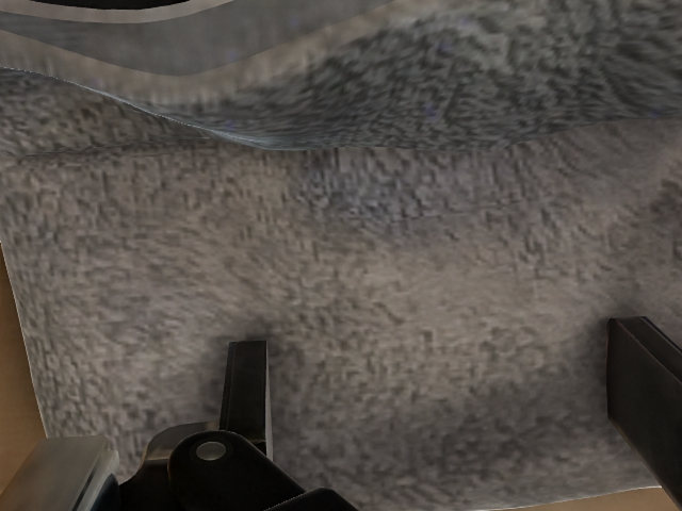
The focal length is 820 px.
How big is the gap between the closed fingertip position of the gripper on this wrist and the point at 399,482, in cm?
2.7

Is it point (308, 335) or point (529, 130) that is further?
point (308, 335)

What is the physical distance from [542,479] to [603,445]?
0.014 metres

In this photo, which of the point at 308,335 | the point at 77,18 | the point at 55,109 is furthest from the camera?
the point at 308,335

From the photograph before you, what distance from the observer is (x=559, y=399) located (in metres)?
0.166

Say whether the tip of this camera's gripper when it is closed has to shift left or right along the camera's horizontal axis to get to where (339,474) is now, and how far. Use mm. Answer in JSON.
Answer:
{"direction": "left", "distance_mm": 20}

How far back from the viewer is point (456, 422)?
165mm

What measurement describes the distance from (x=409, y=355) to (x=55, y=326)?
0.068 meters

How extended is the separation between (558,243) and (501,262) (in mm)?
12

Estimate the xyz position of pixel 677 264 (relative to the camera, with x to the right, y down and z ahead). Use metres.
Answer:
(0.066, 0.002, 0.161)

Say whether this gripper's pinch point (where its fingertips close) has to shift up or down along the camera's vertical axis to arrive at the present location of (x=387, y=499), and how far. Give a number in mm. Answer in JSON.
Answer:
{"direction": "down", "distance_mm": 29}

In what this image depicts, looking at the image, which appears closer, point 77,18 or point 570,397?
point 77,18

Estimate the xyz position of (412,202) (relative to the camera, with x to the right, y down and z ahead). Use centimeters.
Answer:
(1.3, -0.9, 14.7)

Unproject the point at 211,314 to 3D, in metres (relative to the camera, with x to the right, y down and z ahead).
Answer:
(-0.025, 0.011, 0.157)

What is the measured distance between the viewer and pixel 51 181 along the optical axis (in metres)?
0.144

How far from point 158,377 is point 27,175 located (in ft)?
0.146

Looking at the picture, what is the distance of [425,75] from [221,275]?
5.7 centimetres

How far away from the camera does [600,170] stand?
15.1 centimetres

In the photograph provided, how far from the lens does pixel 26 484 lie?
0.102 metres

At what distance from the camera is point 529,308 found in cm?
16.1

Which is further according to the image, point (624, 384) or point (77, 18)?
point (624, 384)

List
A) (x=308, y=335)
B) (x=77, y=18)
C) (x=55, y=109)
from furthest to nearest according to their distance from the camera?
(x=308, y=335) → (x=55, y=109) → (x=77, y=18)

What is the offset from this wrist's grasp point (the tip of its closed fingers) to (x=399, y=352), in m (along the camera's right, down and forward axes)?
(-0.008, -0.002, -0.009)

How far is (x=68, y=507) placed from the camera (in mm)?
98

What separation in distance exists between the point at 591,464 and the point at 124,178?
0.358 feet

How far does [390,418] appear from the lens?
0.165m

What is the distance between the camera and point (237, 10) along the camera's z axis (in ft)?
0.335
